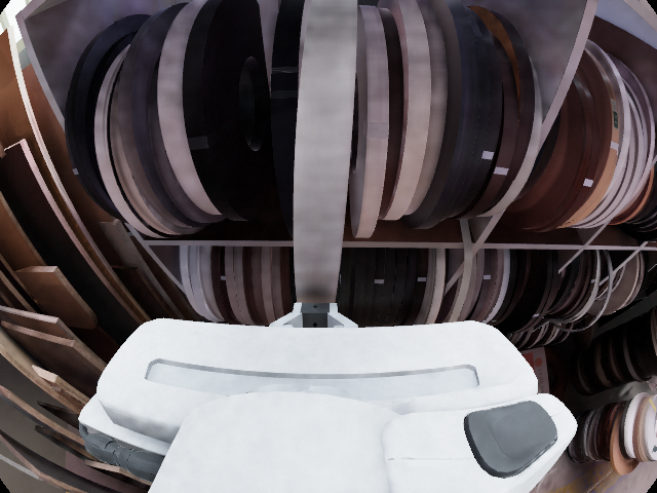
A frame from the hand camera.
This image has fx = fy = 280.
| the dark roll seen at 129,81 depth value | 8 in |
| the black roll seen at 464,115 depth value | 9 in |
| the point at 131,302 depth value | 28 in |
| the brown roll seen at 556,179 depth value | 12 in |
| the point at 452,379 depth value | 4 in |
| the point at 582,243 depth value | 19 in |
